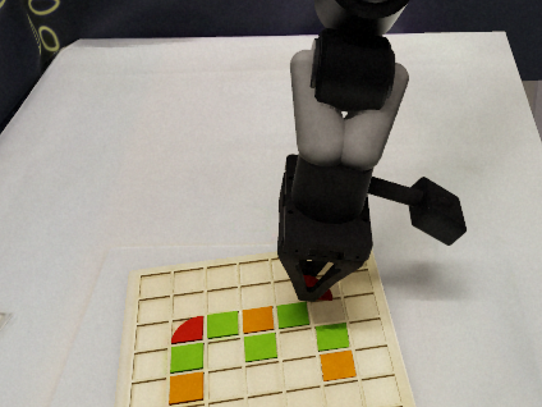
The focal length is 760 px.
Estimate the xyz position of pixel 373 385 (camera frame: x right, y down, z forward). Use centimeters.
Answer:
(8.0, 14.0, 59.1)

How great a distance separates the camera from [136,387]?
0.620 metres

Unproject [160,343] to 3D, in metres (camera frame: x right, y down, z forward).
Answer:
(-0.089, 0.114, 0.651)

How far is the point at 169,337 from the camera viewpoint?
0.651 m

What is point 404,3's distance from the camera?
50.2cm

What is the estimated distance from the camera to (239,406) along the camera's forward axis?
0.594 meters

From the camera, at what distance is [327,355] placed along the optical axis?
2.019 ft

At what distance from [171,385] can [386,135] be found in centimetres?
25.6

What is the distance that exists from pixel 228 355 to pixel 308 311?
0.077 m

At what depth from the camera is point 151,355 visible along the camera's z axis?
2.109 ft

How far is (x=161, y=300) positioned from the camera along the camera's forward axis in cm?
68.9

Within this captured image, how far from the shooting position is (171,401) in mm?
602

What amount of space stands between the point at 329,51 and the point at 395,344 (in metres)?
0.246

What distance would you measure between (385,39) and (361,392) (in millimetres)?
265

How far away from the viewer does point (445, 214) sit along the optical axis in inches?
22.61

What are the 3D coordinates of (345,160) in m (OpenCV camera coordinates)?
(0.053, -0.031, 0.541)
